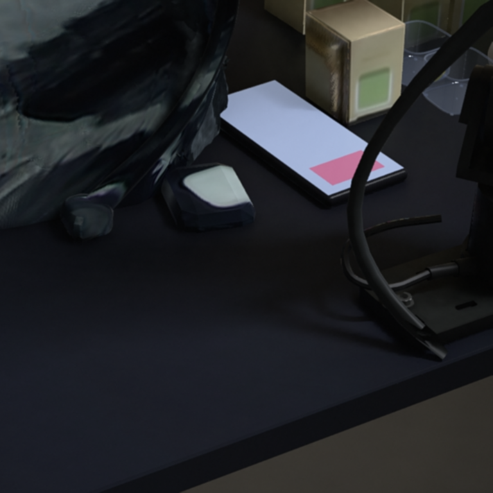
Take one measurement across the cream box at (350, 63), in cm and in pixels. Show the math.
Actual size ≈ 7.1 cm
Edges: (305, 63), (402, 63)
Size in pixels = 402 - 305 = 97 px
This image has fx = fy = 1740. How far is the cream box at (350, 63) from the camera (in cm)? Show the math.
Depth = focal length * actual size / size in pixels = 1740 * 7.1 / 97 = 127.4 cm
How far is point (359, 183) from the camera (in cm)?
102.3
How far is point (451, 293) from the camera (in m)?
1.069
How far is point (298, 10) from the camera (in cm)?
137.2
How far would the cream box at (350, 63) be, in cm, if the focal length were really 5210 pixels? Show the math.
Depth = focal length * actual size / size in pixels = 5210 * 7.1 / 97 = 381.4 cm
